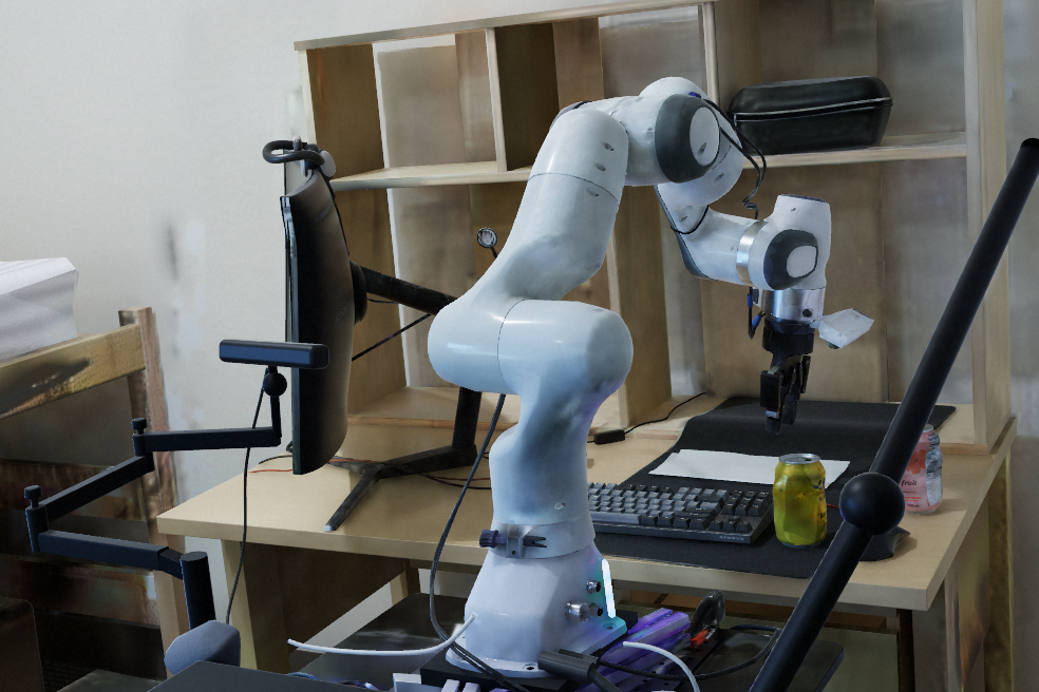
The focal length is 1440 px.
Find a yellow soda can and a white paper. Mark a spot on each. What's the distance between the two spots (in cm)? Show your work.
Yellow soda can: pixel (804, 530), depth: about 194.0 cm
White paper: pixel (740, 463), depth: about 233.6 cm
Offset across the image: about 6.0 cm
Depth offset = 233.6 - 194.0 = 39.6 cm
Total distance = sqrt(offset across the image^2 + depth offset^2) = sqrt(6.0^2 + 39.6^2) = 40.1 cm
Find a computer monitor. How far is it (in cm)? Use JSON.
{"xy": [339, 288], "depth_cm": 219.8}
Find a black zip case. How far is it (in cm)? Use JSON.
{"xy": [798, 115], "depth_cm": 230.0}
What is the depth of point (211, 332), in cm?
338.5
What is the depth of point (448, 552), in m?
2.131
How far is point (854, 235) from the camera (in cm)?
251.7
